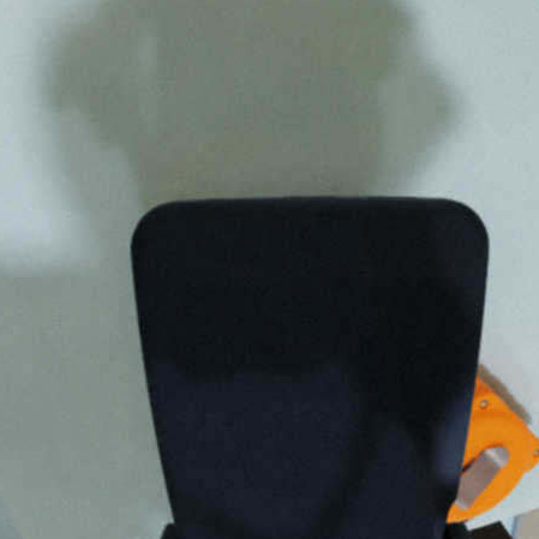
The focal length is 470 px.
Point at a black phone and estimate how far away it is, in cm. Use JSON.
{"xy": [264, 430], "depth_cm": 10.9}
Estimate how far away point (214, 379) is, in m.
0.104
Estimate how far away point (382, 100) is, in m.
0.174
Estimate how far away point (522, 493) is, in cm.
25.5
